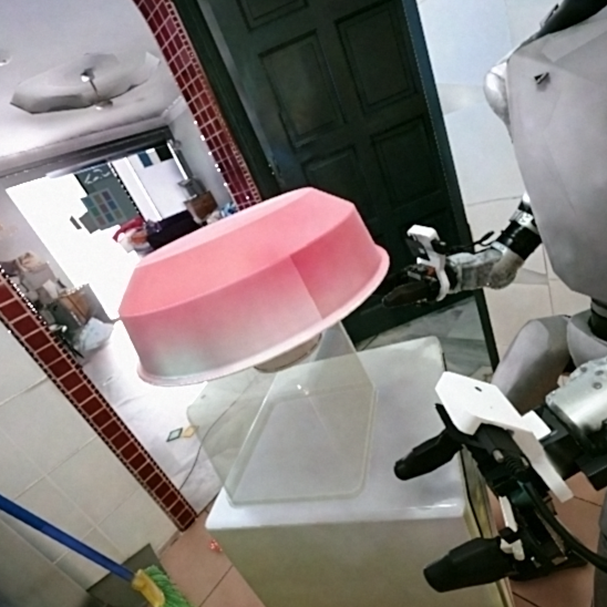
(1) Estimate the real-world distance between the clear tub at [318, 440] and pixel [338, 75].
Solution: My estimate is 157.9cm.
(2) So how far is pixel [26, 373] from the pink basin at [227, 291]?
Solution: Around 112.7cm, point to point.
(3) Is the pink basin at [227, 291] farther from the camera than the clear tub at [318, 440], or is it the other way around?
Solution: I think the clear tub.
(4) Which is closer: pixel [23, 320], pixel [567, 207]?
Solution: Pixel [567, 207].
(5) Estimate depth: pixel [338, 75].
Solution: Maybe 147.9cm.
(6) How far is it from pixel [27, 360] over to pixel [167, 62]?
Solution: That's roughly 123.8cm.
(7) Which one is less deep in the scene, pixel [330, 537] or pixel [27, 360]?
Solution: The closer one is pixel [330, 537].
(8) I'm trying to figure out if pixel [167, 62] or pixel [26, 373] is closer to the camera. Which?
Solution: That would be pixel [26, 373].
